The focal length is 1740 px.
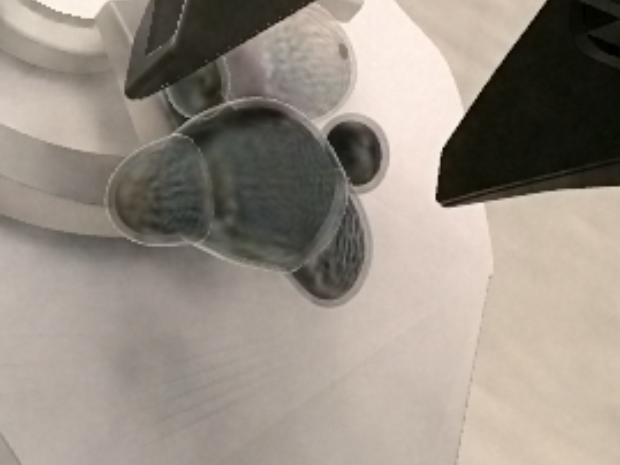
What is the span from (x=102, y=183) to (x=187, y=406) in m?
0.045

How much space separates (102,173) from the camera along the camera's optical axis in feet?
1.094

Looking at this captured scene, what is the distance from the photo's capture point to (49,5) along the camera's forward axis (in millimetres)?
345

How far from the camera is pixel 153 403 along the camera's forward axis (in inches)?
12.71

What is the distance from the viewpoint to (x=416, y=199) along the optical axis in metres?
0.399

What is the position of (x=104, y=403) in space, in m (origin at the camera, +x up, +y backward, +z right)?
(-0.031, -0.316, -0.037)

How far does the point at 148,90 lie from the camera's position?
0.298 metres

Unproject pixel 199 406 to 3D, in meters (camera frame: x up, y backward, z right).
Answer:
(-0.033, -0.329, -0.021)

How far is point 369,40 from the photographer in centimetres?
42.4

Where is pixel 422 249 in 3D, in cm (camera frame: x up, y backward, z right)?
(-0.4, -39.1, 2.5)

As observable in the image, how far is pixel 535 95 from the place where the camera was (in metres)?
0.321

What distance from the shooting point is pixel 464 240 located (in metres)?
0.401

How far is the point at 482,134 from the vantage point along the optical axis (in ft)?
1.085
